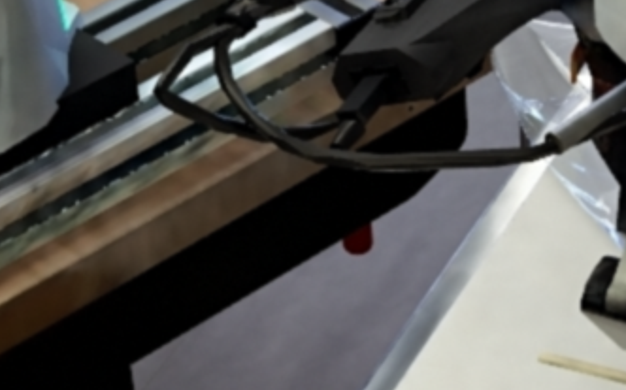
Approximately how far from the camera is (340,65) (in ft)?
3.378

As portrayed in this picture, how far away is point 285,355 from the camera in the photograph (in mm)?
2675

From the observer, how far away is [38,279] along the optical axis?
1.510 meters

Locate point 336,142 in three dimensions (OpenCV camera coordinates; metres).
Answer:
(0.008, -0.018, 1.004)

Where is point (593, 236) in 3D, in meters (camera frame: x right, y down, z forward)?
(0.126, 0.019, 1.341)

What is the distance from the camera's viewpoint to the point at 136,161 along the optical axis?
156.7 cm

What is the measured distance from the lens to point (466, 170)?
2.890 meters

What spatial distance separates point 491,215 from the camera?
4.752 ft

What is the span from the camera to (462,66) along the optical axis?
1.024 m

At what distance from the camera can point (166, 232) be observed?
1.558m

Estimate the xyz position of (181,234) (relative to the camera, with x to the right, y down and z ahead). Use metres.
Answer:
(-0.068, 0.021, 1.566)

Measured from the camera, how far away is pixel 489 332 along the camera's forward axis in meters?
1.289
